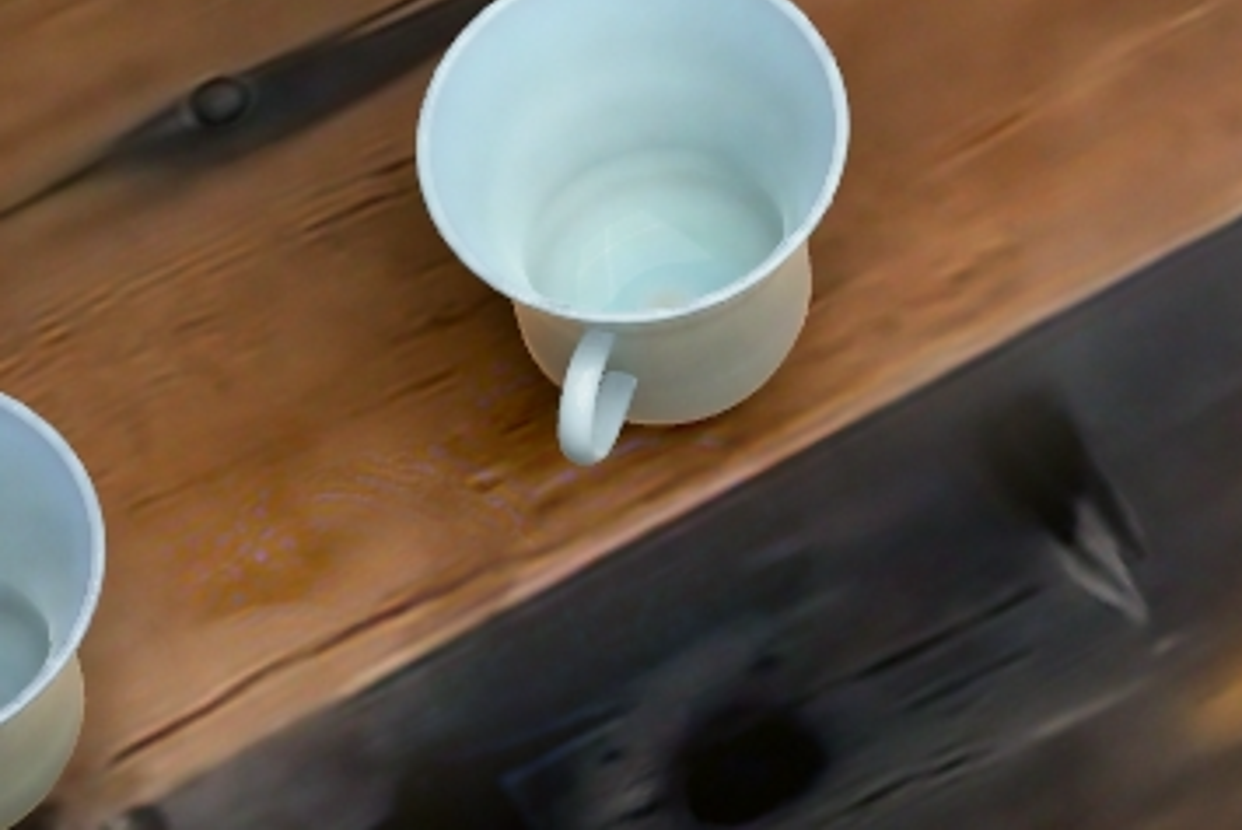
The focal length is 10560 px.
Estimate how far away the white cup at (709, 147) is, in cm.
217.3
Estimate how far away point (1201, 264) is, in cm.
221.3
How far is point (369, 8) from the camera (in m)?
2.254
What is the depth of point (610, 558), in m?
2.181
